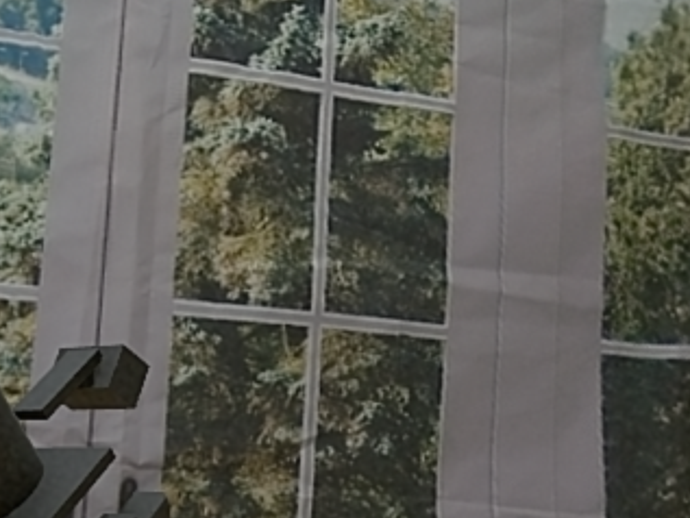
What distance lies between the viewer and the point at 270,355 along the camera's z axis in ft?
3.167

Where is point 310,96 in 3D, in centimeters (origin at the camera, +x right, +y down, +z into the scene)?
(-2.9, -13.7, 102.2)

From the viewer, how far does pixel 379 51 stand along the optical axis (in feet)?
3.449

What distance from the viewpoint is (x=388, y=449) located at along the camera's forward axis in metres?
0.989

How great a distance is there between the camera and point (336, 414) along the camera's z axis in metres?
0.980

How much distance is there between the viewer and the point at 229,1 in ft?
3.329

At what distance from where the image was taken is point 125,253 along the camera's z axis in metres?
0.943

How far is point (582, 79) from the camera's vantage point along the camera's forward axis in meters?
1.108

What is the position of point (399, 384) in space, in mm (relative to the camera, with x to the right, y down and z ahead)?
(46, 105, 999)

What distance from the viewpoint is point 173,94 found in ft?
3.229

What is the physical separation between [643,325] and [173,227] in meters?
0.439

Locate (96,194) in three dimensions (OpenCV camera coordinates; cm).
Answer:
(-19.3, -5.0, 94.5)

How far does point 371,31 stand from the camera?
1.052 m
